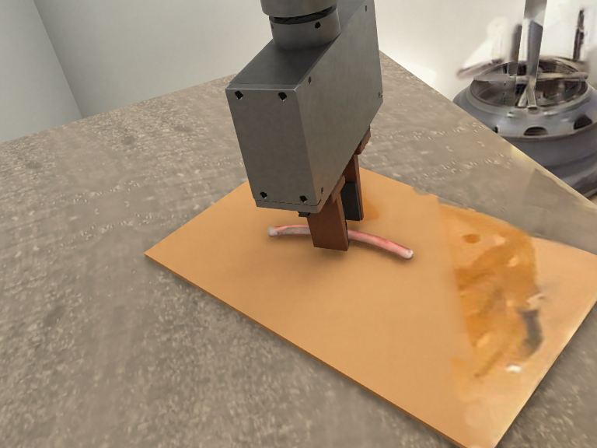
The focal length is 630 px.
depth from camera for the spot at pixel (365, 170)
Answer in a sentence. It's about 21.9 inches away.
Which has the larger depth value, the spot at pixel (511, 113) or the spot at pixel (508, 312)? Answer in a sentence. The spot at pixel (511, 113) is more distant.
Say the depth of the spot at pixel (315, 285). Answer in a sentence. The spot at pixel (315, 285) sits about 17.7 inches away.
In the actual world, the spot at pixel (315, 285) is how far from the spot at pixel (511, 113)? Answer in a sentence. That's roughly 64.1 inches.
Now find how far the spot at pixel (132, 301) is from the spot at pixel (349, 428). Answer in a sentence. I get 8.0 inches.
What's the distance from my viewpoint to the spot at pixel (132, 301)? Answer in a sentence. It's about 18.7 inches away.
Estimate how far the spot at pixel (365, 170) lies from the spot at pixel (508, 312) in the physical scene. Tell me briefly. Approximately 8.0 inches.
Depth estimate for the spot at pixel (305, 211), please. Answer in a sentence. It's about 15.0 inches away.
